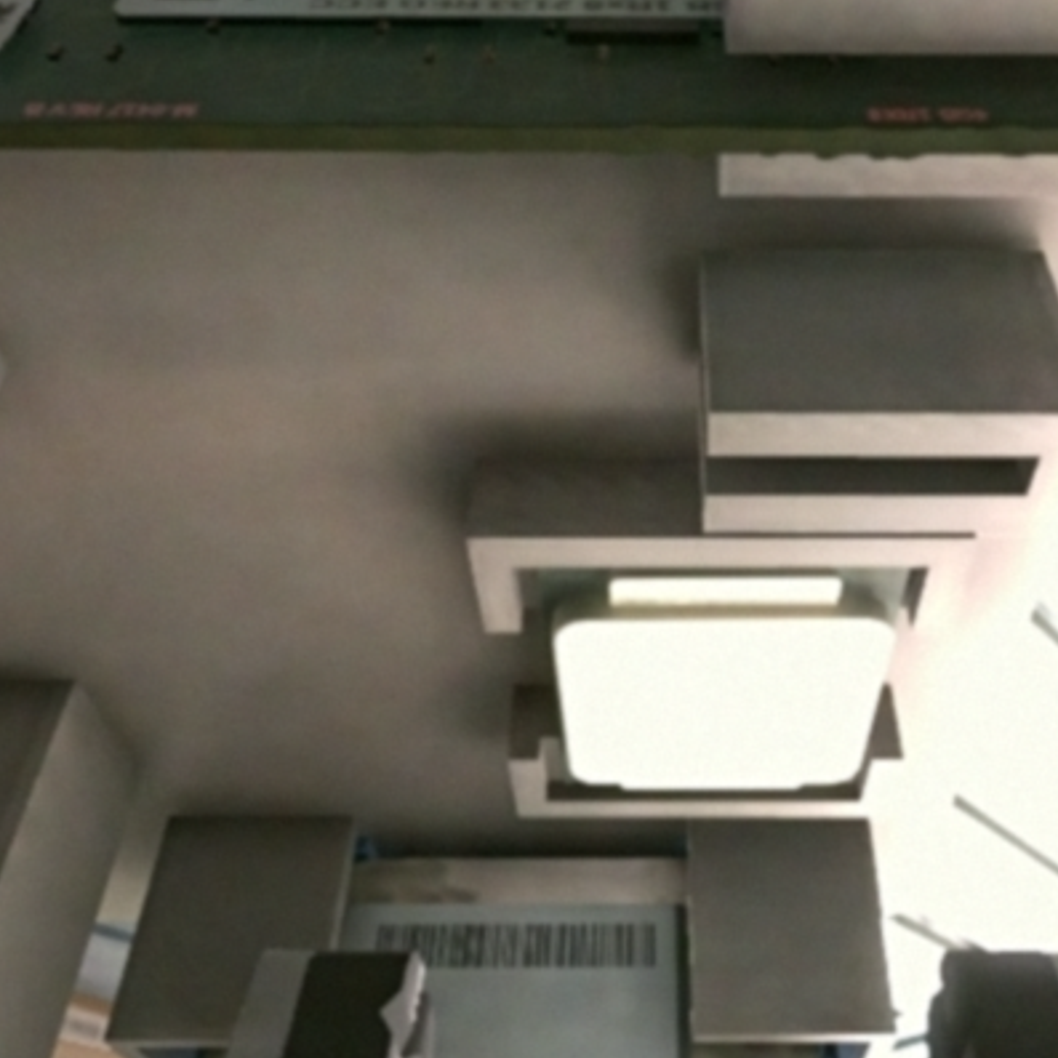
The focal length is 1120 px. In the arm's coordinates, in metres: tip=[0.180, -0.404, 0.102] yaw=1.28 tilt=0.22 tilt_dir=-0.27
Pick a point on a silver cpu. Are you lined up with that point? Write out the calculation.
Silver cpu: pixel (675, 696)
Going straight down, the gripper lands at: (675, 655)
Error right in the picture ≈ 0.001 m
Error up in the picture ≈ -0.009 m
Picture right, in the arm's axes = (cos(yaw), sin(yaw)) = (cos(1.28), sin(1.28)) = (0.287, 0.958)
Picture up, in the arm's axes = (-sin(yaw), cos(yaw)) = (-0.958, 0.287)
Move = error right × picture right + error up × picture up = 0.001 × (0.287, 0.958) + (-0.009) × (-0.958, 0.287) = (0.009, -0.002) m
Target = tip + move = (0.180, -0.404) + (0.009, -0.002) = (0.189, -0.406) m
Length of the move = √(0.009² + (-0.002)²) = 0.009 m
Lined up (within 0.02 m)? 0.009 < 0.02, so yes
